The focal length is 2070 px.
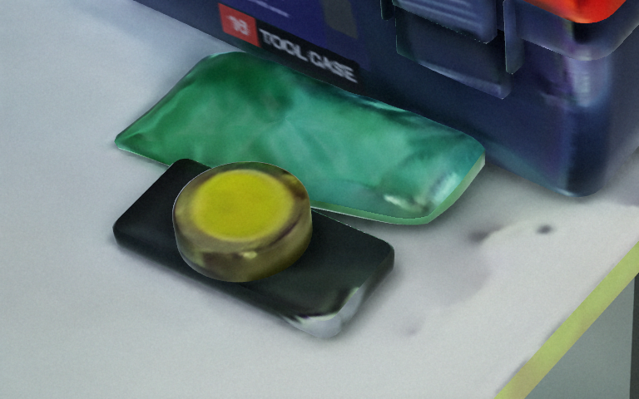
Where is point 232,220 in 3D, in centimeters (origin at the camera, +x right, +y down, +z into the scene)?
(-4.4, 1.1, 105.3)

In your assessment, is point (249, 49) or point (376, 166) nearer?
point (376, 166)

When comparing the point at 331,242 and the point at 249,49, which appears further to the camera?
the point at 249,49

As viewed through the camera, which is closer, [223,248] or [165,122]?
[223,248]

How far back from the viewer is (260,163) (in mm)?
1082

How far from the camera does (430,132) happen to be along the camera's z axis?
3.609 feet

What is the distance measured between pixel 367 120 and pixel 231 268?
0.413ft

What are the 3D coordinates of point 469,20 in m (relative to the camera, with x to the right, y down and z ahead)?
(0.074, -0.088, 1.015)

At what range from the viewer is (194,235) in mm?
1047

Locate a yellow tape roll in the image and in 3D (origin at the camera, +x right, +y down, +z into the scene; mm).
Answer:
(238, 220), at (-41, 11, 1052)

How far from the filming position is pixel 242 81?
115.2 cm

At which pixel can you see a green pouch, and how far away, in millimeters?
[413, 186], 1084 millimeters

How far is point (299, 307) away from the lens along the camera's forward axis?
1033 mm

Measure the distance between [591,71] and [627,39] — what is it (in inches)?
1.04

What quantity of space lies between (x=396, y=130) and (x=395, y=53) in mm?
41

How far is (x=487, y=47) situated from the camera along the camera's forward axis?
1030mm

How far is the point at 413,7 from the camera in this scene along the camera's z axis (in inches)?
40.78

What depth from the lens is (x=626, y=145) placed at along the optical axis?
3.580 feet

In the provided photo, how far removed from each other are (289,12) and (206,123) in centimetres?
7.6
